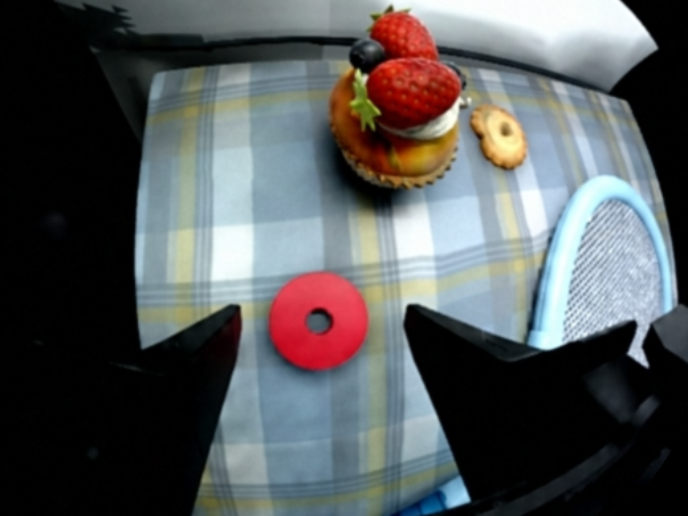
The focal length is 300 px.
- how far to strafe and how far to raise or lower to aim at the small tan cookie
- right by 4.1 in; up by 3.4 in
- How much reach is still needed along the approach axis to get level with the point at column 511, row 74?
- 3.7 in
- How should the TCP move, along its own three axes, to reach the point at column 349, row 170?
- right by 0.7 in; up by 2.0 in; forward by 2.2 in
